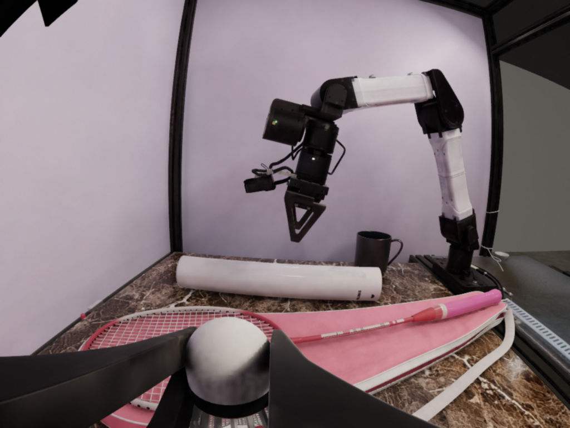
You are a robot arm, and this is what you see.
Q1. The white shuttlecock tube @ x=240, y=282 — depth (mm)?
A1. 505

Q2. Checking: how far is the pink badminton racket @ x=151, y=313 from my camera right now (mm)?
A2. 362

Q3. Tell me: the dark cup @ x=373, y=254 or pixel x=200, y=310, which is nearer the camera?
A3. pixel x=200, y=310

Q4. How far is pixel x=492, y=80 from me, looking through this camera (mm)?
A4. 687

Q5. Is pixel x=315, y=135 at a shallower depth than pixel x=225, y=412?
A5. No

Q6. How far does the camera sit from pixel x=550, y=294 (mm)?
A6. 453

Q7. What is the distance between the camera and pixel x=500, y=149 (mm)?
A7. 713

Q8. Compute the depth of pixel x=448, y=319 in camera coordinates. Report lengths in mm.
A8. 376

